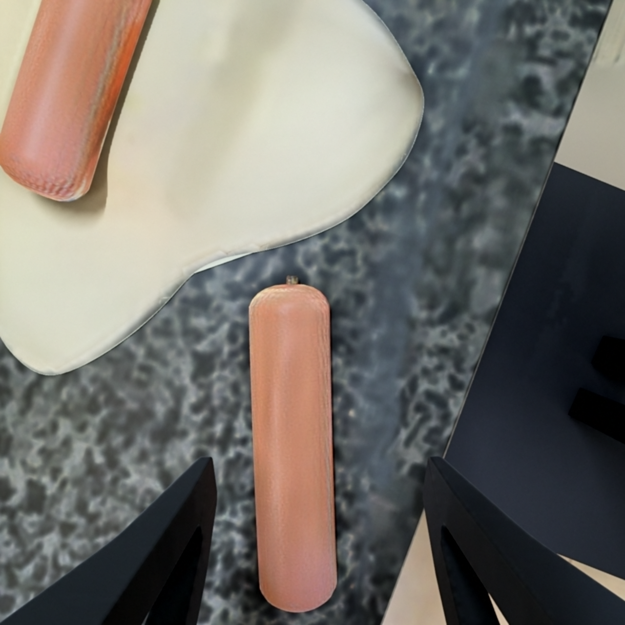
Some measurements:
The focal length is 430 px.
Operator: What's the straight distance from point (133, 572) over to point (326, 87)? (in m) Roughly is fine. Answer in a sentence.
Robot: The segment joining point (133, 572) and point (326, 87) has a length of 0.13 meters.
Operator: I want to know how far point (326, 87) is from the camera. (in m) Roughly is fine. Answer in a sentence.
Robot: In camera coordinates, point (326, 87) has a depth of 0.13 meters.
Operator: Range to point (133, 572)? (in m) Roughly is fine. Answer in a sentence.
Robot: Point (133, 572) is at a depth of 0.06 meters.
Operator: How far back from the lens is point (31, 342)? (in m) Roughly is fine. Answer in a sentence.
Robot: Point (31, 342) sits 0.14 meters from the camera.
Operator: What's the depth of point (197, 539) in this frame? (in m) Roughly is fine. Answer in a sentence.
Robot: The z-distance from the camera to point (197, 539) is 0.09 meters.
